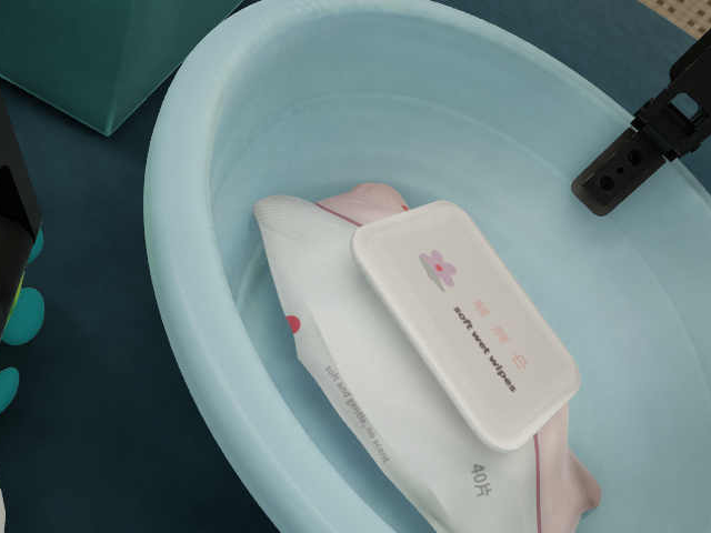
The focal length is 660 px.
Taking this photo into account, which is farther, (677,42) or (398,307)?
(677,42)

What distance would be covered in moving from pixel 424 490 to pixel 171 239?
0.412ft

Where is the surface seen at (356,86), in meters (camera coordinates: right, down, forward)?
(0.000, -0.074, 0.270)

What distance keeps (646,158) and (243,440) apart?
22.2cm

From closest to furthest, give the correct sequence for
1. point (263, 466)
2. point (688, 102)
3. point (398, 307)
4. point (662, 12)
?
point (263, 466) < point (398, 307) < point (688, 102) < point (662, 12)

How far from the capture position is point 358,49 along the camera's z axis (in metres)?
0.26

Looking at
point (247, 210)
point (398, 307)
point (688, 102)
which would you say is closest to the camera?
point (398, 307)

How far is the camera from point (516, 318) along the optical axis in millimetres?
247

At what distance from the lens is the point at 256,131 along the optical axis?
0.768ft

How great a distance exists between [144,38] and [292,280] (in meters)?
0.11

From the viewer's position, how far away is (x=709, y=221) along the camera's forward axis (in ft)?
0.92

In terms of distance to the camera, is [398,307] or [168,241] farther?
[398,307]

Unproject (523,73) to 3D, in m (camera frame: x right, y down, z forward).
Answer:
(0.075, -0.085, 0.291)

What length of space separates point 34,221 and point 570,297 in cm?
26.2

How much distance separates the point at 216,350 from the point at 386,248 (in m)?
0.10

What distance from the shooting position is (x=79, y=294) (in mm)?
238

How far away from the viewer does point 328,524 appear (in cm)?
12.9

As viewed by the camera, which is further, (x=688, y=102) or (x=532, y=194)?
(x=688, y=102)

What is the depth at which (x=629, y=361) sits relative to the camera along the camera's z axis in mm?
296

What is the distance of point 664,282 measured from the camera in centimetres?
29.3

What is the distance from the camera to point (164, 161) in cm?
16.3

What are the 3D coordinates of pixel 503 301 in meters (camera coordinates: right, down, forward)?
(0.056, 0.013, 0.249)

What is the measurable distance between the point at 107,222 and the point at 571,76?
20.7 centimetres
